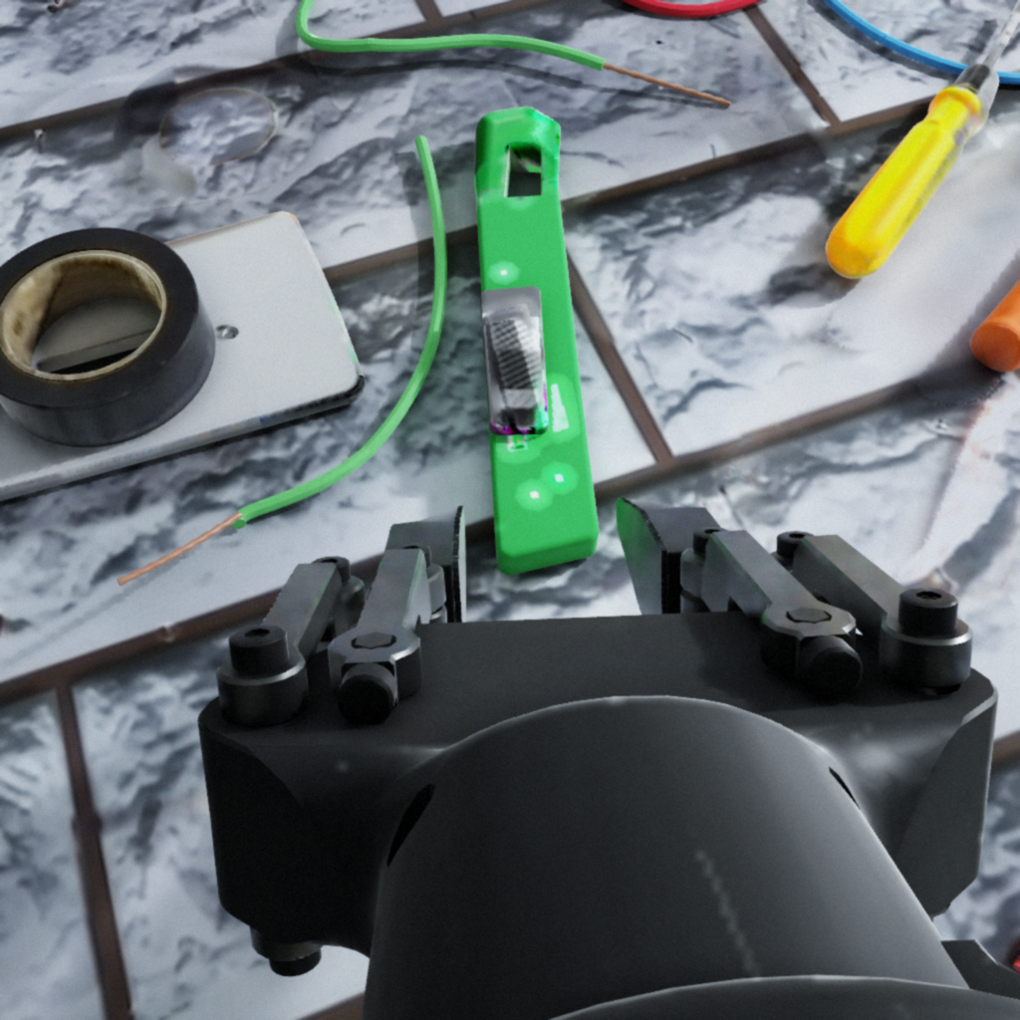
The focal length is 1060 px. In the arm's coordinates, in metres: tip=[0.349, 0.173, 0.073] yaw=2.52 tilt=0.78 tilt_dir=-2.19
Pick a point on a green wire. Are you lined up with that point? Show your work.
Green wire: at (585, 58)
Going straight down, the gripper lands at: (539, 534)
Offset right in the picture ~ 0.025 m
Offset up in the picture ~ 0.168 m
Picture right, in the arm's axes = (cos(yaw), sin(yaw)) = (cos(2.52), sin(2.52)) = (-0.813, 0.582)
Picture up, in the arm's axes = (-sin(yaw), cos(yaw)) = (-0.582, -0.813)
Move = offset right * picture right + offset up * picture up = 0.025 * (-0.813, 0.582) + 0.168 * (-0.582, -0.813) = (-0.118, -0.122) m
Goal = tip + move = (0.349, 0.173) + (-0.118, -0.122) = (0.231, 0.051) m
Length of the move = sqrt((-0.118)**2 + (-0.122)**2) = 0.170 m
Lined up (within 0.02 m)? 0.170 >= 0.02, so no
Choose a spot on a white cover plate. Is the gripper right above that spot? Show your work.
White cover plate: at (305, 335)
Going straight down, the gripper lands at: (539, 534)
Offset right in the picture ~ -0.059 m
Offset up in the picture ~ 0.066 m
Picture right, in the arm's axes = (cos(yaw), sin(yaw)) = (cos(2.52), sin(2.52)) = (-0.813, 0.582)
Picture up, in the arm's axes = (-sin(yaw), cos(yaw)) = (-0.582, -0.813)
Move = offset right * picture right + offset up * picture up = -0.059 * (-0.813, 0.582) + 0.066 * (-0.582, -0.813) = (0.010, -0.088) m
Goal = tip + move = (0.349, 0.173) + (0.010, -0.088) = (0.359, 0.085) m
Length of the move = sqrt(0.010**2 + (-0.088)**2) = 0.089 m
Lined up (within 0.02 m)? 0.089 >= 0.02, so no
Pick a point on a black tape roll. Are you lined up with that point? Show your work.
Black tape roll: at (172, 347)
Going straight down, the gripper lands at: (539, 534)
Offset right in the picture ~ -0.086 m
Offset up in the picture ~ 0.050 m
Picture right, in the arm's axes = (cos(yaw), sin(yaw)) = (cos(2.52), sin(2.52)) = (-0.813, 0.582)
Picture up, in the arm's axes = (-sin(yaw), cos(yaw)) = (-0.582, -0.813)
Move = offset right * picture right + offset up * picture up = -0.086 * (-0.813, 0.582) + 0.050 * (-0.582, -0.813) = (0.041, -0.091) m
Goal = tip + move = (0.349, 0.173) + (0.041, -0.091) = (0.390, 0.082) m
Length of the move = sqrt(0.041**2 + (-0.091)**2) = 0.100 m
Lined up (within 0.02 m)? 0.100 >= 0.02, so no
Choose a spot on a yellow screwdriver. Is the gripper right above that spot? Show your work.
Yellow screwdriver: at (894, 182)
Going straight down, the gripper lands at: (539, 534)
Offset right in the picture ~ 0.104 m
Offset up in the picture ~ 0.100 m
Picture right, in the arm's axes = (cos(yaw), sin(yaw)) = (cos(2.52), sin(2.52)) = (-0.813, 0.582)
Picture up, in the arm's axes = (-sin(yaw), cos(yaw)) = (-0.582, -0.813)
Move = offset right * picture right + offset up * picture up = 0.104 * (-0.813, 0.582) + 0.100 * (-0.582, -0.813) = (-0.143, -0.021) m
Goal = tip + move = (0.349, 0.173) + (-0.143, -0.021) = (0.206, 0.152) m
Length of the move = sqrt((-0.143)**2 + (-0.021)**2) = 0.145 m
Lined up (within 0.02 m)? 0.145 >= 0.02, so no
